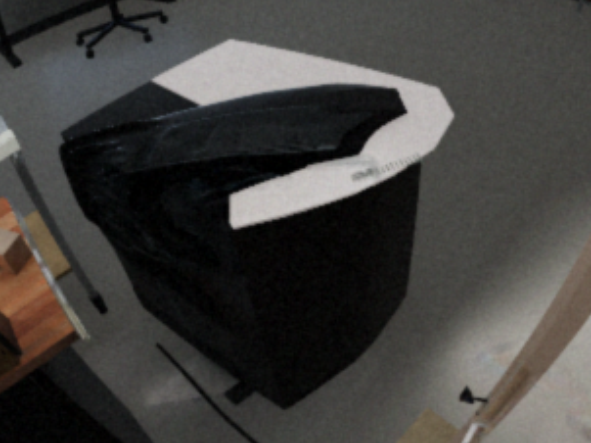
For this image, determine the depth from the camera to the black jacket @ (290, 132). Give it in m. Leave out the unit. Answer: 0.510
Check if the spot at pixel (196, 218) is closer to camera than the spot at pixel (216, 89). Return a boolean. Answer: true
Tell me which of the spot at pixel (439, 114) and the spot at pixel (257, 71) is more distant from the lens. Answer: spot at pixel (257, 71)
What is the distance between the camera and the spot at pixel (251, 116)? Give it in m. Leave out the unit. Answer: 0.533
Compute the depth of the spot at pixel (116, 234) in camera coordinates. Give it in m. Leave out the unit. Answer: 0.644
